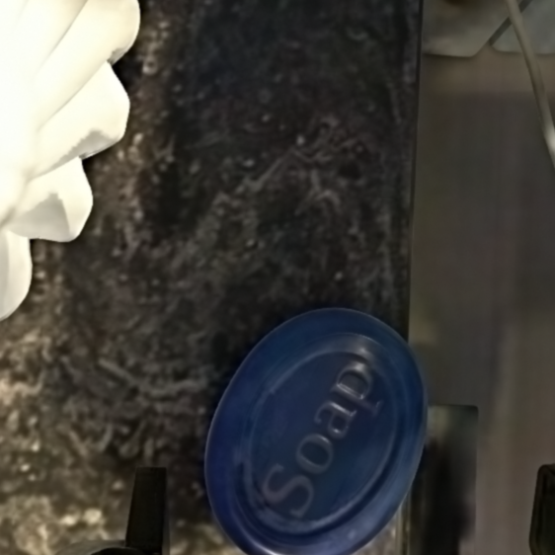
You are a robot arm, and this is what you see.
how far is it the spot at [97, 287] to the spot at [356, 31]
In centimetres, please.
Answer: 11.2 centimetres.
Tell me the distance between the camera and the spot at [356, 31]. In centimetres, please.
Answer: 25.2 centimetres.
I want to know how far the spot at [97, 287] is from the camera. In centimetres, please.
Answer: 22.5 centimetres.
